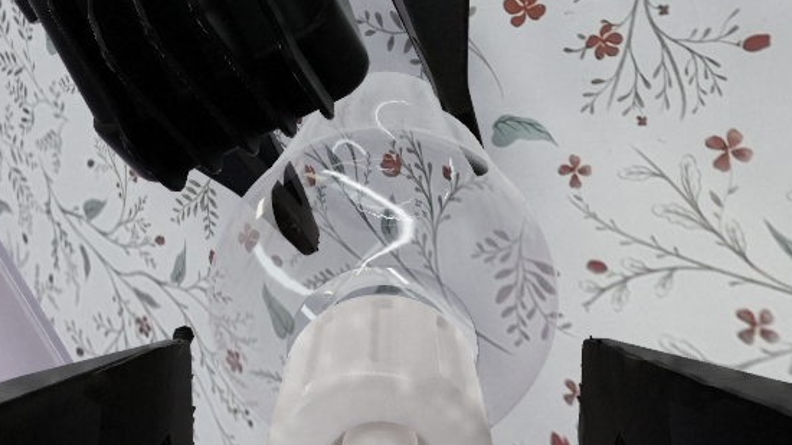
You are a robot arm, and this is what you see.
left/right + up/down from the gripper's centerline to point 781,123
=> Go 12.8 cm right and 1.5 cm up.
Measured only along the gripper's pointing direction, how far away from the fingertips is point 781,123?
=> That'd be 13.6 cm.
